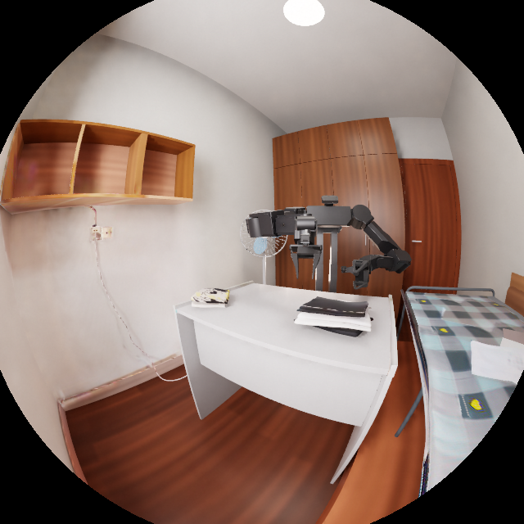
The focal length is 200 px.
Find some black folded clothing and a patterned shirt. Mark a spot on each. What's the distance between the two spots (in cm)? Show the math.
Black folded clothing: pixel (340, 308), depth ≈ 51.3 cm
Patterned shirt: pixel (201, 294), depth ≈ 82.7 cm
Offset in the image plane ≈ 49.2 cm
Depth offset = 82.7 − 51.3 = 31.4 cm
Distance = √(offset in the image plane² + depth offset²) = √(49.2² + 31.4²) = 58.4 cm
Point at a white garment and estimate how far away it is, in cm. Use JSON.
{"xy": [354, 323], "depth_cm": 46.6}
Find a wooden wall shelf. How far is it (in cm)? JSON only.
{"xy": [147, 161], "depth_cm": 107.6}
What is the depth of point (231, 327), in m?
0.606
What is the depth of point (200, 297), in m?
0.786
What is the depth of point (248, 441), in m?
0.710
